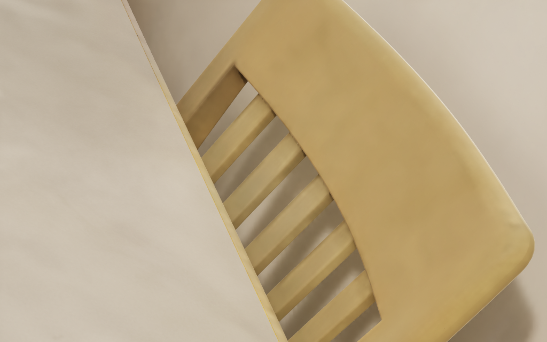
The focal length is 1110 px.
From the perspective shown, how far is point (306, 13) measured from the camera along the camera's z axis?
0.92 meters

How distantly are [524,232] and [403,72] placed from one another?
22.3 cm

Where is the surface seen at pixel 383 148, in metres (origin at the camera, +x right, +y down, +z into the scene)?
(0.077, -0.016, 0.778)

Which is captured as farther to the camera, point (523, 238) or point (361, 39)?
point (361, 39)

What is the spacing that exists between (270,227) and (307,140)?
7.3cm

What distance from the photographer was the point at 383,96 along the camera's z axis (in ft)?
2.65

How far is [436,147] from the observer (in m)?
0.73

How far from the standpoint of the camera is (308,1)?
92.6 cm

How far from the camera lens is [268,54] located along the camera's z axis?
0.93 metres

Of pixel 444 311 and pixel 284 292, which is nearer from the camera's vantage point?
pixel 444 311

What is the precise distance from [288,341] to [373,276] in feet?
0.27

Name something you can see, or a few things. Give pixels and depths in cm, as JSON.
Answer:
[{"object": "chair", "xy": [359, 118], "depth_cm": 81.8}]

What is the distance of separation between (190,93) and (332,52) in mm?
159

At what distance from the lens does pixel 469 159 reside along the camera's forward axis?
0.70 metres

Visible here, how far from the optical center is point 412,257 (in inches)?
26.77

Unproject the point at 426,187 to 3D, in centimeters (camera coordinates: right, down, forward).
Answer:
(9.8, 1.1, 71.4)

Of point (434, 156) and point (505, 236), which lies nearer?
point (505, 236)

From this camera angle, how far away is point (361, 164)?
78.7cm
